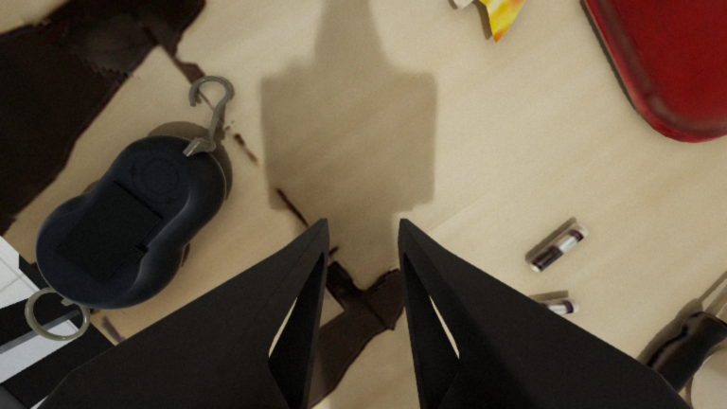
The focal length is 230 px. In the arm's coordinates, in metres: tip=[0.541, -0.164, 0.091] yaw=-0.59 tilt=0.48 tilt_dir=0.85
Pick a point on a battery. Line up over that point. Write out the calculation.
Battery: pixel (556, 253)
Going straight down, the gripper lands at: (358, 211)
Error right in the image: about 0.136 m
Error up in the image: about -0.028 m
Image right, in the arm's axes = (cos(yaw), sin(yaw)) = (cos(-0.59), sin(-0.59)) = (0.831, -0.556)
Image up, in the arm's axes = (-sin(yaw), cos(yaw)) = (0.556, 0.831)
Move = error right * image right + error up * image up = 0.136 * (0.831, -0.556) + (-0.028) * (0.556, 0.831) = (0.097, -0.099) m
Goal = tip + move = (0.541, -0.164) + (0.097, -0.099) = (0.638, -0.263) m
Length of the move = sqrt(0.097^2 + (-0.099)^2) = 0.139 m
Already lined up (within 0.02 m)? 0.139 >= 0.02, so no
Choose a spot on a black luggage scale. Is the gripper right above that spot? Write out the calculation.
Black luggage scale: pixel (168, 173)
Going straight down, the gripper lands at: (358, 211)
Error right in the image: about -0.101 m
Error up in the image: about 0.025 m
Image right, in the arm's axes = (cos(yaw), sin(yaw)) = (cos(-0.59), sin(-0.59)) = (0.831, -0.556)
Image up, in the arm's axes = (-sin(yaw), cos(yaw)) = (0.556, 0.831)
Move = error right * image right + error up * image up = -0.101 * (0.831, -0.556) + 0.025 * (0.556, 0.831) = (-0.070, 0.077) m
Goal = tip + move = (0.541, -0.164) + (-0.070, 0.077) = (0.471, -0.087) m
Length of the move = sqrt((-0.070)^2 + 0.077^2) = 0.104 m
Lined up (within 0.02 m)? 0.104 >= 0.02, so no
